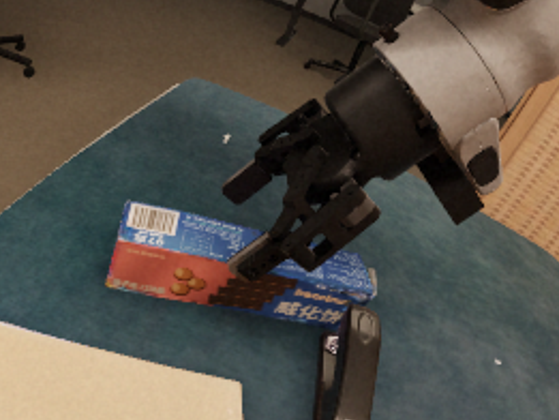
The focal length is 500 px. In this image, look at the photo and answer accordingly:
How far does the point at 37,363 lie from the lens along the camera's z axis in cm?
28.1

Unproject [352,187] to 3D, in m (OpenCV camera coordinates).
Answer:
(0.042, -0.013, 0.287)

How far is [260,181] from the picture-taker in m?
0.400

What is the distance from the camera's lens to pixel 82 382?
0.930 ft

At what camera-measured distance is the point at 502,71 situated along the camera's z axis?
0.274 meters

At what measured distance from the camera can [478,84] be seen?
0.909ft

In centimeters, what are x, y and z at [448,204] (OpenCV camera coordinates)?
(11.4, -0.6, 32.5)

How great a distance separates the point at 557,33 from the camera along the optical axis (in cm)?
26.0

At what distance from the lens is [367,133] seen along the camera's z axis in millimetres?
301

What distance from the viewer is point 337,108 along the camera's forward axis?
0.309 meters

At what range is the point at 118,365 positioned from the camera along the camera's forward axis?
1.000ft
